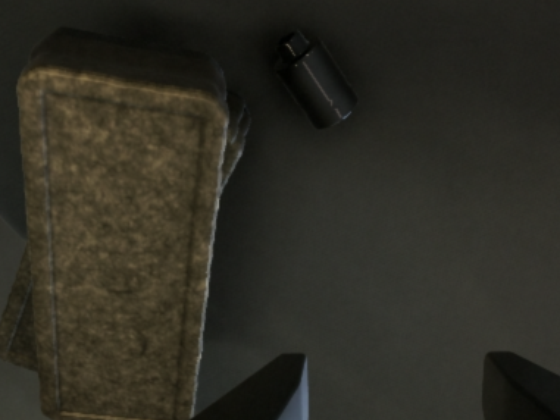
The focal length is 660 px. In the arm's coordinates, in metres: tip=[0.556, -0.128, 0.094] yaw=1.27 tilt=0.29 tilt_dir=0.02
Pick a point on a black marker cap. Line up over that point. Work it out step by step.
Black marker cap: at (316, 91)
Where the gripper would land: (332, 110)
Error right in the picture ≈ -0.005 m
Error up in the picture ≈ 0.007 m
Picture right, in the arm's axes = (cos(yaw), sin(yaw)) = (cos(1.27), sin(1.27)) = (0.296, 0.955)
Picture up, in the arm's axes = (-sin(yaw), cos(yaw)) = (-0.955, 0.296)
Move = error right × picture right + error up × picture up = -0.005 × (0.296, 0.955) + 0.007 × (-0.955, 0.296) = (-0.008, -0.003) m
Target = tip + move = (0.556, -0.128) + (-0.008, -0.003) = (0.548, -0.131) m
Length of the move = √((-0.008)² + (-0.003)²) = 0.009 m
Lined up already (within 0.02 m)? 0.009 < 0.02, so yes
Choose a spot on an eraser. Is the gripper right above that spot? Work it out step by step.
Eraser: at (125, 240)
Where the gripper would land: (332, 110)
Error right in the picture ≈ -0.062 m
Error up in the picture ≈ -0.018 m
Picture right, in the arm's axes = (cos(yaw), sin(yaw)) = (cos(1.27), sin(1.27)) = (0.296, 0.955)
Picture up, in the arm's axes = (-sin(yaw), cos(yaw)) = (-0.955, 0.296)
Move = error right × picture right + error up × picture up = -0.062 × (0.296, 0.955) + (-0.018) × (-0.955, 0.296) = (-0.001, -0.065) m
Target = tip + move = (0.556, -0.128) + (-0.001, -0.065) = (0.555, -0.193) m
Length of the move = √((-0.001)² + (-0.065)²) = 0.065 m
Lined up (within 0.02 m)? 0.065 ≥ 0.02, so no
